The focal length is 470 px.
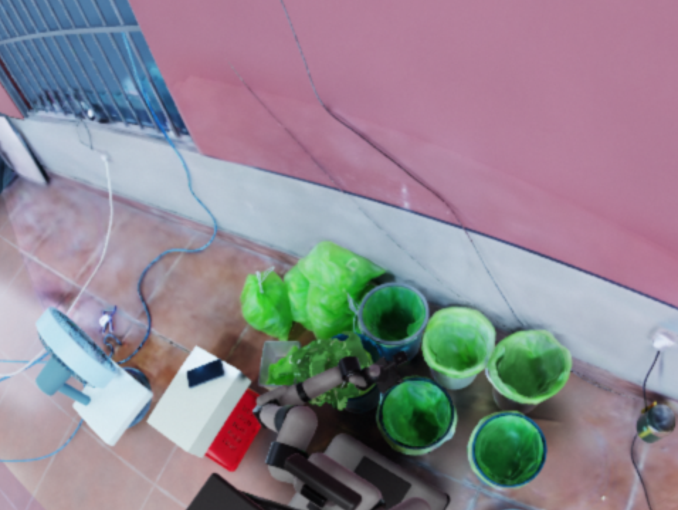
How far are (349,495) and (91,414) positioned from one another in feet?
4.882

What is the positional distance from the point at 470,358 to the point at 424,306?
31.8cm

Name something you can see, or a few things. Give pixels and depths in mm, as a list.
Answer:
- tied bag (348, 280): 1802 mm
- fan (122, 392): 1839 mm
- white box (170, 416): 1589 mm
- green lined bucket (417, 407): 1725 mm

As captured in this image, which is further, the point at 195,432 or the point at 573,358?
the point at 573,358

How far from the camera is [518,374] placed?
175.7cm

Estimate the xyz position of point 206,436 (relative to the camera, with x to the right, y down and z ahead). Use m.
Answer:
(-0.494, 0.652, 1.584)

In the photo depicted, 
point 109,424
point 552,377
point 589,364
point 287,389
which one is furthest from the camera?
point 109,424

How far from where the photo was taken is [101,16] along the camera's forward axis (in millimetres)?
1494

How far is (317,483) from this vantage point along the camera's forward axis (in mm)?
868

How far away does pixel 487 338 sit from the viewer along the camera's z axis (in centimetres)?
163.4

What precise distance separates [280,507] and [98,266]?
7.271 feet

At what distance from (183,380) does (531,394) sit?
1.353 metres

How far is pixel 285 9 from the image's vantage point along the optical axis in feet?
3.615

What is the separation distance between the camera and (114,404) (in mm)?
1812

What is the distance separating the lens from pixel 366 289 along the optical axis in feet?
6.327

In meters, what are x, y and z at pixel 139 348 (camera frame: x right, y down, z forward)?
(-1.001, 0.447, 2.176)

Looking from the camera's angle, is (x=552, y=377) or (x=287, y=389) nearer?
(x=287, y=389)

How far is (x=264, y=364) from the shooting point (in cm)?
191.3
